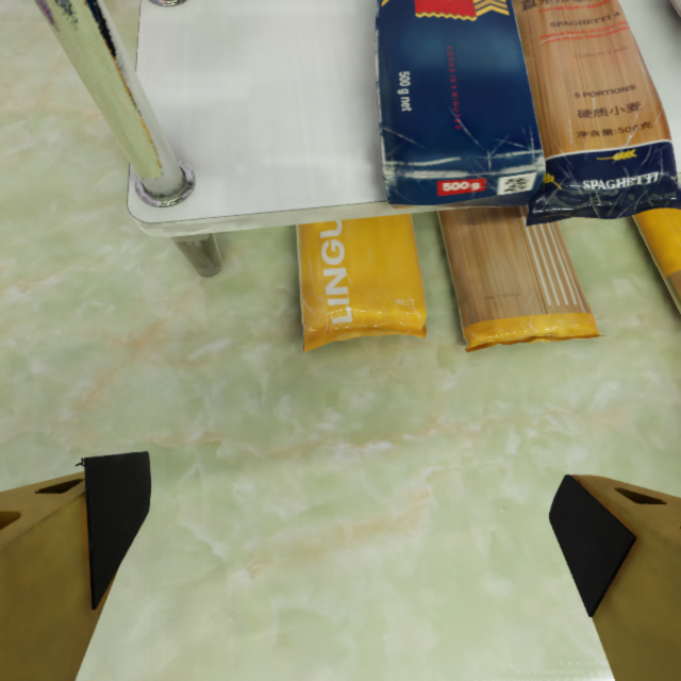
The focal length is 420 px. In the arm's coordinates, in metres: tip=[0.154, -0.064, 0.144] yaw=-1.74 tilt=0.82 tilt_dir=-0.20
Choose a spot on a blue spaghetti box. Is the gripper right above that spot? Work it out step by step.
Blue spaghetti box: at (449, 159)
Where the gripper would land: (335, 494)
Offset right in the image: about 0.047 m
Offset up in the image: about 0.145 m
Image right, in the arm's axes = (cos(yaw), sin(yaw)) = (cos(-1.74), sin(-1.74)) = (-0.168, -0.986)
Image up, in the arm's axes = (-sin(yaw), cos(yaw)) = (0.986, -0.168)
Move = offset right * image right + offset up * image up = 0.047 * (-0.168, -0.986) + 0.145 * (0.986, -0.168) = (0.135, -0.071) m
Target = tip + move = (0.154, -0.064) + (0.135, -0.071) = (0.289, -0.135) m
Distance to move = sqrt(0.135^2 + (-0.071)^2) = 0.153 m
Lined up (within 0.02 m)? 0.153 >= 0.02, so no
